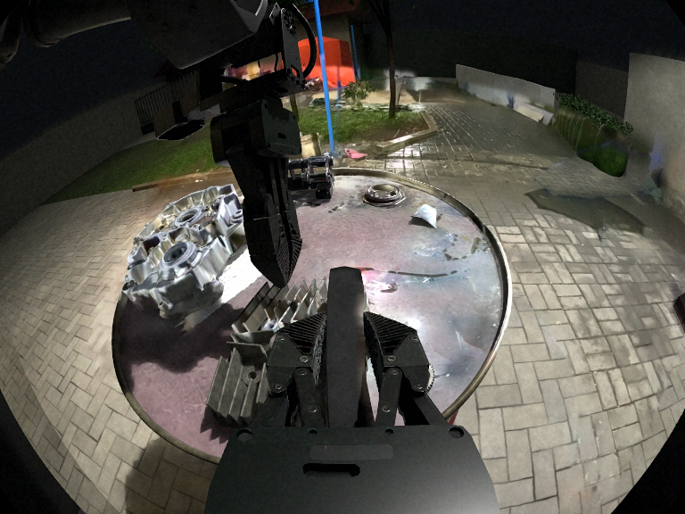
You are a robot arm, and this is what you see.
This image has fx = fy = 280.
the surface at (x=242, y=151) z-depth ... 21 centimeters
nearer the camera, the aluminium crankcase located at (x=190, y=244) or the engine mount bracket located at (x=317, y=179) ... the aluminium crankcase
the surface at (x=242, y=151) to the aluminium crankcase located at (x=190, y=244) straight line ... 20 centimeters
